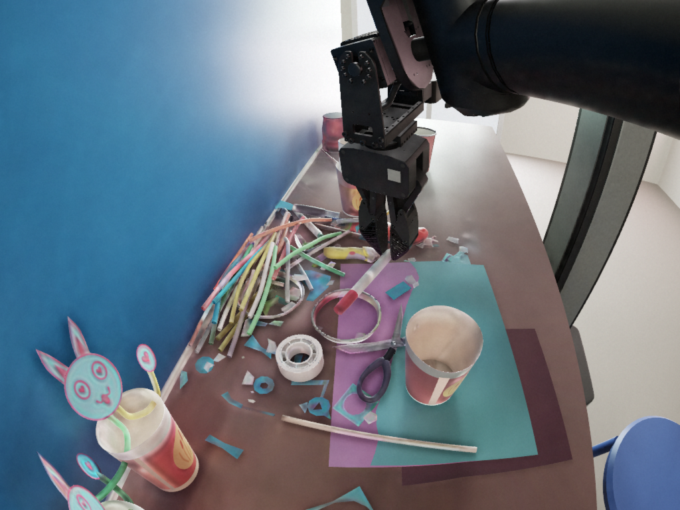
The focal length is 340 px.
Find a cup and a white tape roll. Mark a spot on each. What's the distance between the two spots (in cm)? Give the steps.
Cup: at (144, 414), depth ≈ 24.9 cm
White tape roll: at (299, 374), depth ≈ 34.6 cm
Difference in the image plane ≈ 13.2 cm
Depth difference = 34.6 - 24.9 = 9.7 cm
Straight-line distance = √(difference in the image plane² + depth difference²) = √(13.2² + 9.7²) = 16.4 cm
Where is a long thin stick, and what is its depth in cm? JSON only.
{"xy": [422, 443], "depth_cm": 28.7}
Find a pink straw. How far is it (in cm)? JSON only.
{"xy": [226, 278], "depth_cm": 44.1}
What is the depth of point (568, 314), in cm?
62.4
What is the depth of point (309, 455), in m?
0.291
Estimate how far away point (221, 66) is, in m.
0.384
